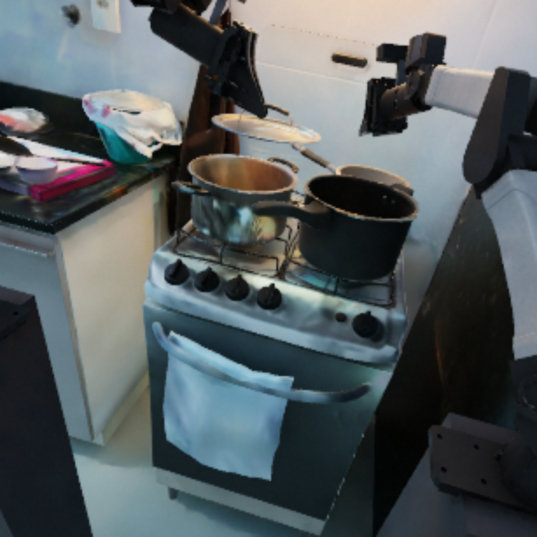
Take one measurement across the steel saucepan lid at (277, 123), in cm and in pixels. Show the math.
Actual size ≈ 16.2 cm
Edge pixels: (224, 113), (314, 131)
Size in pixels = √((314 - 224)² + (131 - 113)²) = 92 px
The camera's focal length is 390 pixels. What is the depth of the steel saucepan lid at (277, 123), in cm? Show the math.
Depth = focal length · actual size / size in pixels = 390 · 16.2 / 92 = 68.7 cm
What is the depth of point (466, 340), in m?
0.863
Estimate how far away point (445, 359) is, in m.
0.963
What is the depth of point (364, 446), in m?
1.474
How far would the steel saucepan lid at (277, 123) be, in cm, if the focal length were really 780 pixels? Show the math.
Depth = focal length · actual size / size in pixels = 780 · 16.2 / 92 = 137.3 cm
